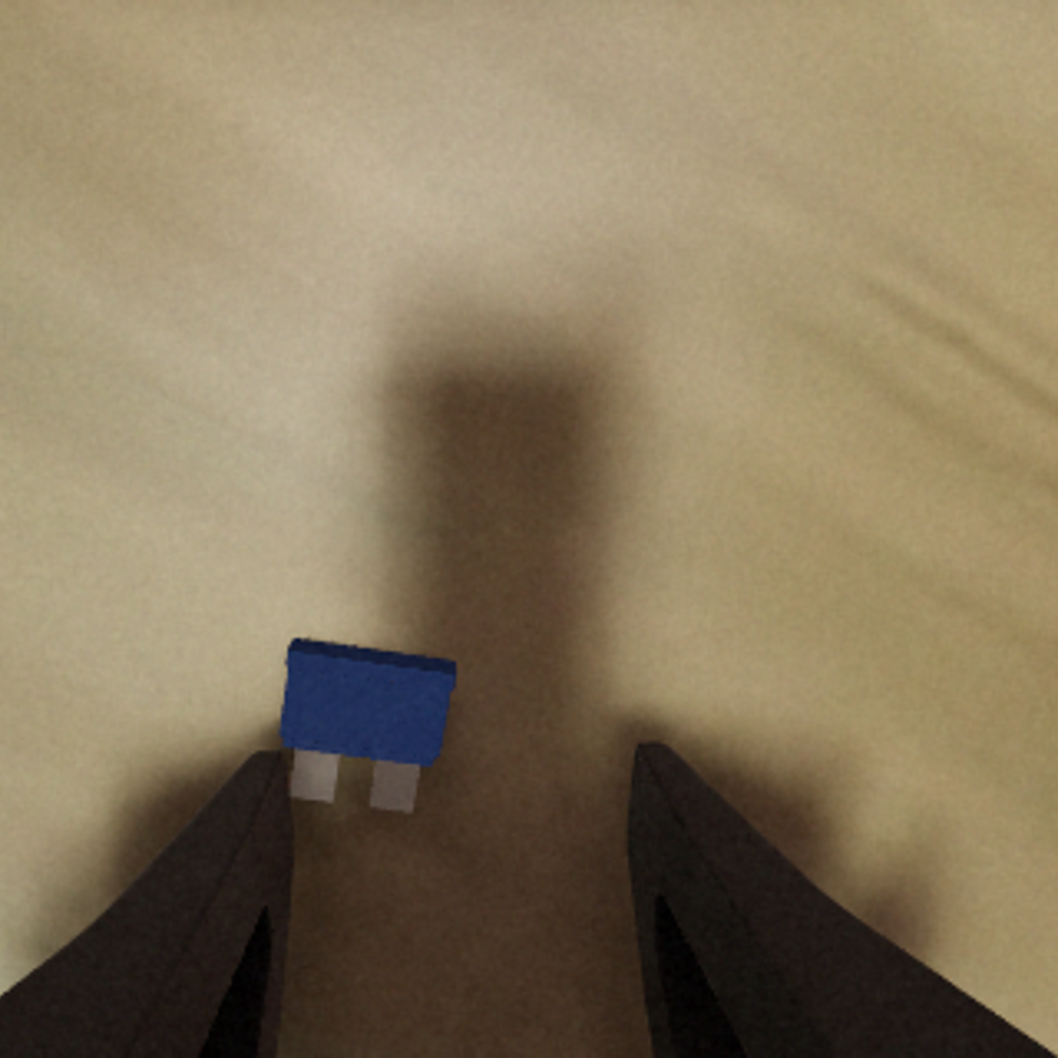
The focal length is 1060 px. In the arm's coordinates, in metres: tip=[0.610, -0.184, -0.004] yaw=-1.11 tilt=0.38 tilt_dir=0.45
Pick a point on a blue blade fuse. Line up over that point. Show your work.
Blue blade fuse: pixel (401, 719)
Going straight down, the gripper lands at: (459, 750)
Gap right in the picture ≈ -0.006 m
Gap up in the picture ≈ 0.005 m
Picture right, in the arm's axes = (cos(yaw), sin(yaw)) = (cos(-1.11), sin(-1.11)) = (0.445, -0.896)
Picture up, in the arm's axes = (-sin(yaw), cos(yaw)) = (0.896, 0.445)
Move = gap right * picture right + gap up * picture up = -0.006 * (0.445, -0.896) + 0.005 * (0.896, 0.445) = (0.002, 0.008) m
Target = tip + move = (0.610, -0.184) + (0.002, 0.008) = (0.612, -0.176) m
Distance to move = sqrt(0.002^2 + 0.008^2) = 0.008 m
Lined up before the move (within 0.02 m)? 0.008 < 0.02, so yes
